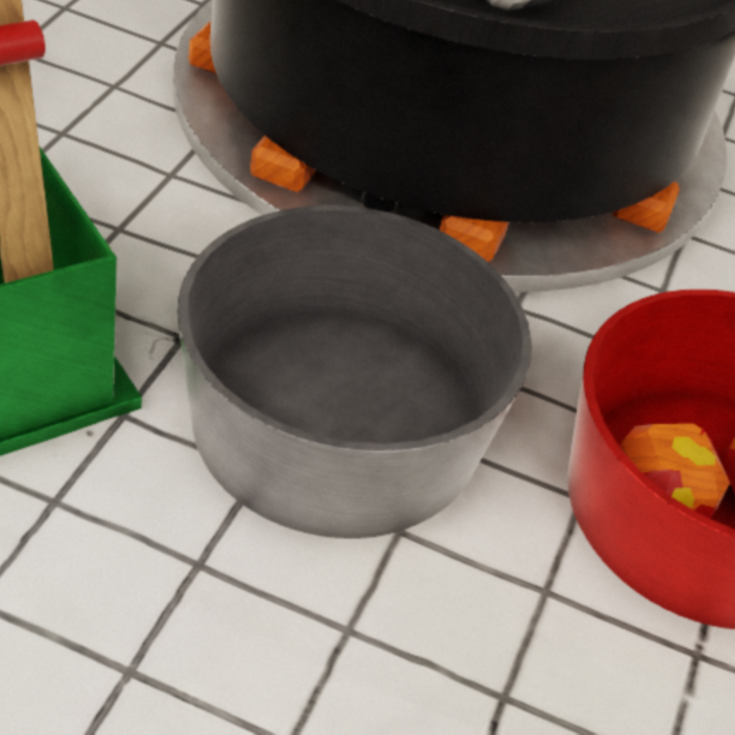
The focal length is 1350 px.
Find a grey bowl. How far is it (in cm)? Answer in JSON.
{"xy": [379, 354], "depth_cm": 45.9}
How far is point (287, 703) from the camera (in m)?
0.365
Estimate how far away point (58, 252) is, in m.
0.415
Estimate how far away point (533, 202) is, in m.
0.494
